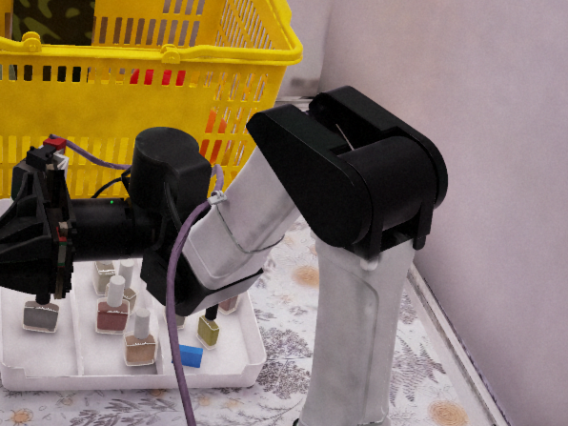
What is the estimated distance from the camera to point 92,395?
1.155 meters

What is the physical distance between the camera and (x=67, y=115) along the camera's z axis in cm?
130.0

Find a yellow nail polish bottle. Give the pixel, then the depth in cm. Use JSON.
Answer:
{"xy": [213, 333], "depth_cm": 121.9}

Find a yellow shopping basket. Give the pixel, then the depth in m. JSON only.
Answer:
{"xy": [27, 118], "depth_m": 1.289}

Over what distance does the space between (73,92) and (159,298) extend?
1.132 feet

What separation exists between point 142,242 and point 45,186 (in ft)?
0.332

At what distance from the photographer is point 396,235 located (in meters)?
0.870

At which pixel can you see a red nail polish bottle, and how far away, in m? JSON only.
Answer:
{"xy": [111, 318], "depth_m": 1.211}

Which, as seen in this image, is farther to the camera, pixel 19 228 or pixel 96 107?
pixel 96 107

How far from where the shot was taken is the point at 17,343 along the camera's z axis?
1190 mm

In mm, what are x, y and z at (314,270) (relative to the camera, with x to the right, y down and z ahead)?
(35, 67, 1381)

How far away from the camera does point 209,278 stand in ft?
3.264

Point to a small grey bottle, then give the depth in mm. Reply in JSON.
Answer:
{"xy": [38, 321], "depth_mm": 1199}

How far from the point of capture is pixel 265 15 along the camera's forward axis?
1.418 m

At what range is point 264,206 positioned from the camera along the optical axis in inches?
36.21

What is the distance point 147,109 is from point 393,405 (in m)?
0.423

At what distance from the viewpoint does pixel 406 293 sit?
137.9cm

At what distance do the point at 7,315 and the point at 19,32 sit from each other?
1.370ft

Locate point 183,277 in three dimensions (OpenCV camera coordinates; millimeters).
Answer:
(-87, 56, 1020)

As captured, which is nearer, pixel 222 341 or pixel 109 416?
pixel 109 416

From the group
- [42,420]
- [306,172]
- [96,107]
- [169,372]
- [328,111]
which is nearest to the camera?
[306,172]
